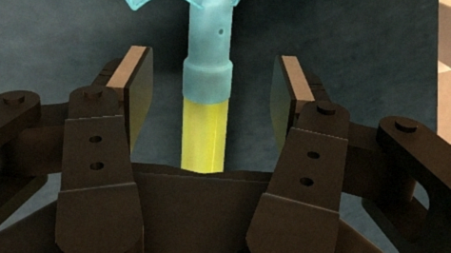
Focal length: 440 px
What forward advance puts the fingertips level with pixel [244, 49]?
Pixel [244, 49]: 3.1 cm.
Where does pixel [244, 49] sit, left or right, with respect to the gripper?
Right, as far as I can tell.
